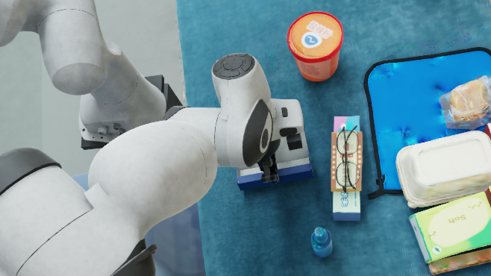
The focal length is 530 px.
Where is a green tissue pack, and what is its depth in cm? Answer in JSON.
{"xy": [471, 227], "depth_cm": 97.6}
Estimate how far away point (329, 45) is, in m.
1.098
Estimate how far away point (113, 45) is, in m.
1.074
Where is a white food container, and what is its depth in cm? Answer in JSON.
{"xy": [459, 157], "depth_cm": 101.3}
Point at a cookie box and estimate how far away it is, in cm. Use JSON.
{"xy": [343, 208], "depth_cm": 106.5}
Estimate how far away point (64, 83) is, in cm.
91.7
